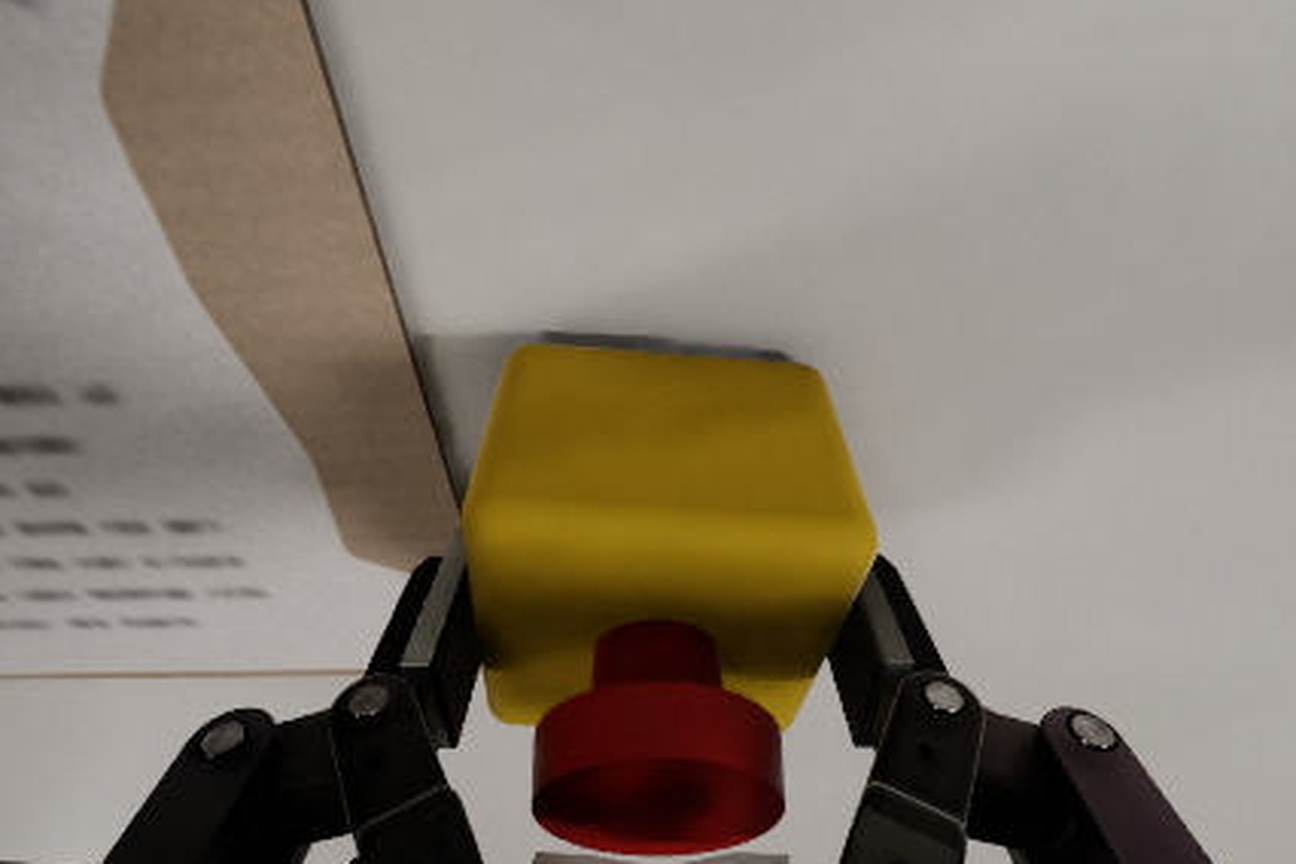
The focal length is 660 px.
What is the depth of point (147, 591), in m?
0.20
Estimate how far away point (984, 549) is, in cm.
19.4
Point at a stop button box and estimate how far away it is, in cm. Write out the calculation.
Pixel: (622, 622)
Opposite edges: (645, 857), (684, 353)
Size in the image = √((684 − 645)² + (857 − 353)²) = 506 px
Physical size ≈ 9.1 cm
Depth = focal length × physical size ÷ size in the image = 660 × 9.1 ÷ 506 = 11.9 cm
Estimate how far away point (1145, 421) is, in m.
0.16
